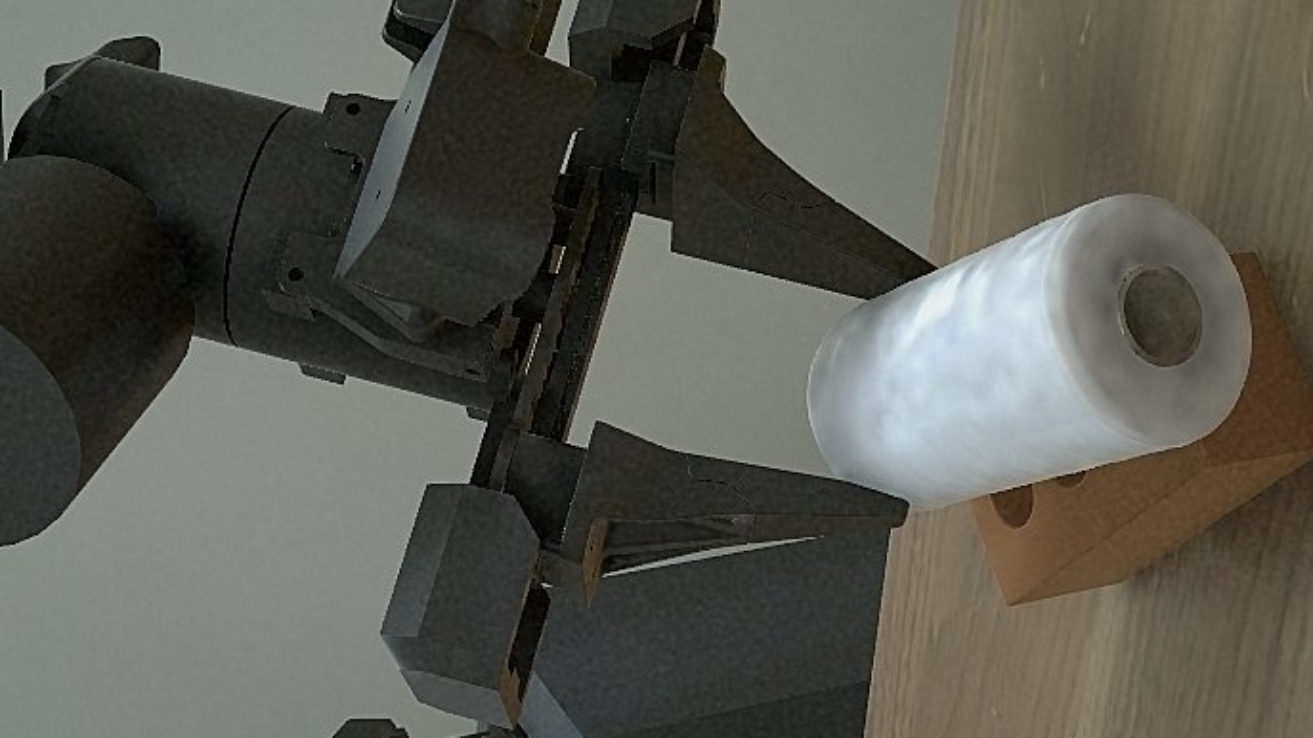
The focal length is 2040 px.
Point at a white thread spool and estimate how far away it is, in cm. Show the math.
Location: (1170, 327)
Edge pixels: (998, 243), (1057, 476)
Size in pixels = √((1057 - 998)² + (476 - 243)²) = 240 px
True size ≈ 4.8 cm
Depth = focal length · true size / size in pixels = 2040 · 4.8 / 240 = 40.8 cm
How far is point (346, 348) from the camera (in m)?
0.45
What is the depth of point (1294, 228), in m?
0.48
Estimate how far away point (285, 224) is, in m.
0.44
